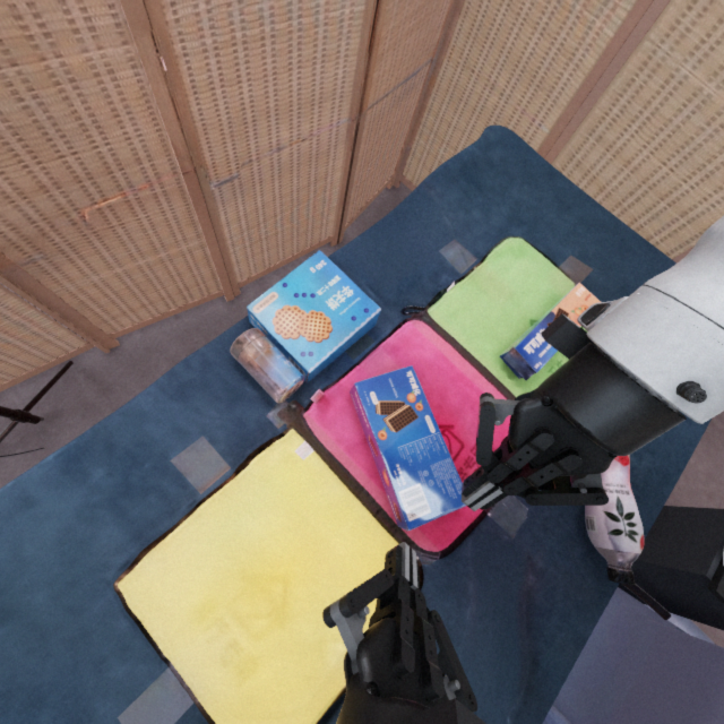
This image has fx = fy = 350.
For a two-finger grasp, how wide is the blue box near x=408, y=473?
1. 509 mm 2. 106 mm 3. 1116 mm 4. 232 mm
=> 2
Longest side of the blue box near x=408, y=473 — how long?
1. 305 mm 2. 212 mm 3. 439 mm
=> 2
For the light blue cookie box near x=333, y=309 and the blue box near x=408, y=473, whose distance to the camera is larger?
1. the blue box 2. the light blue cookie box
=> 2
